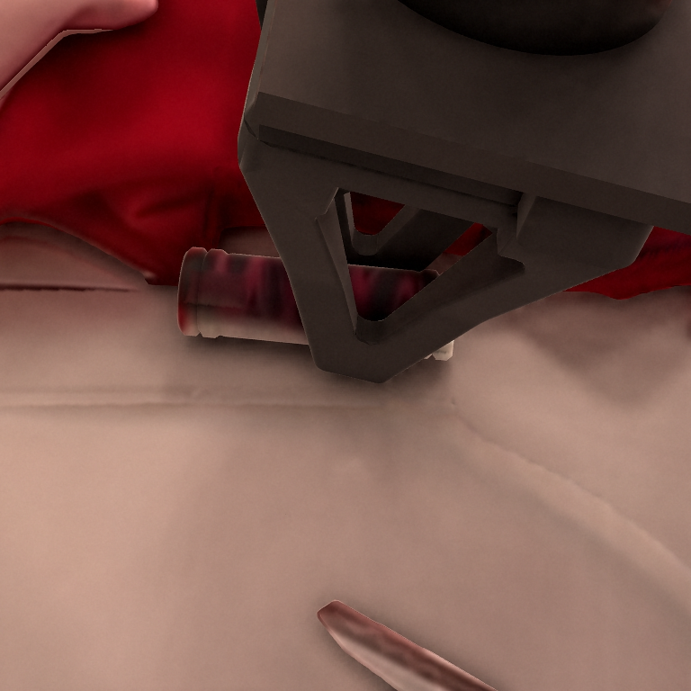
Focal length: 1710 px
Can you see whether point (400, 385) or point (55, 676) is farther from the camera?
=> Point (400, 385)
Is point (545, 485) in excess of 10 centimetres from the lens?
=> Yes
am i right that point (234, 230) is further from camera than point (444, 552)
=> Yes
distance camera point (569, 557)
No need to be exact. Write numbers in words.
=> Thirty-one centimetres
